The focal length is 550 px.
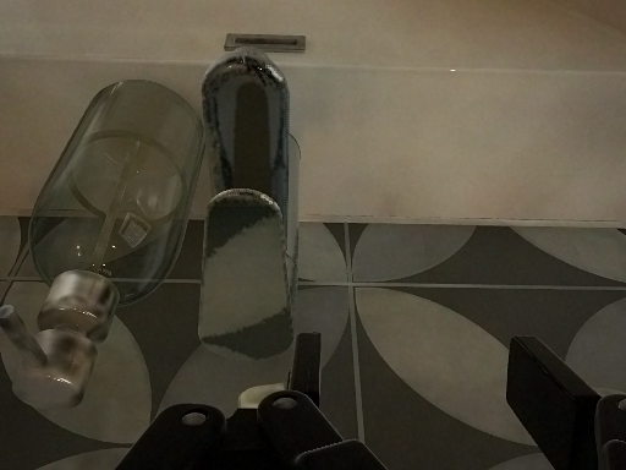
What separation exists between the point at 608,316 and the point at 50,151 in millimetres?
383

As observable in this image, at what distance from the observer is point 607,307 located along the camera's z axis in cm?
35.7

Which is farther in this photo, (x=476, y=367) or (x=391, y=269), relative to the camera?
(x=391, y=269)

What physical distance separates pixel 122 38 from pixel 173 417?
29.4 centimetres

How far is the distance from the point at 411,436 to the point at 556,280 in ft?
0.527

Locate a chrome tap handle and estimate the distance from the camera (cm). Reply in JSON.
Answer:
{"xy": [245, 328], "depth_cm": 25.6}

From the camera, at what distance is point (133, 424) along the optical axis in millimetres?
289

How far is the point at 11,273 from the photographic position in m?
0.361

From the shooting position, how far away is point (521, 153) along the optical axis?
37.0 centimetres

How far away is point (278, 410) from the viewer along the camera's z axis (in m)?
0.111

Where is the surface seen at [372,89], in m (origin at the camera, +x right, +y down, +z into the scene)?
(0.037, -0.089, 0.336)

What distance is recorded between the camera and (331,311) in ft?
1.139

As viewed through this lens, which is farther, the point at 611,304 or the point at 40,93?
the point at 611,304

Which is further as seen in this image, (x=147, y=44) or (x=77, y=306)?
(x=147, y=44)

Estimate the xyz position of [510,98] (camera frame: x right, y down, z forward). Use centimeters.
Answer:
(12.3, -8.5, 34.1)

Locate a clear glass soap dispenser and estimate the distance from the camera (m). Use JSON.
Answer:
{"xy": [136, 137], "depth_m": 0.285}

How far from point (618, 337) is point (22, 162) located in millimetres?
406

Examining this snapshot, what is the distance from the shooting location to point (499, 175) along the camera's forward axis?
1.256 feet

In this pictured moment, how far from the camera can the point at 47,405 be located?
0.222 meters
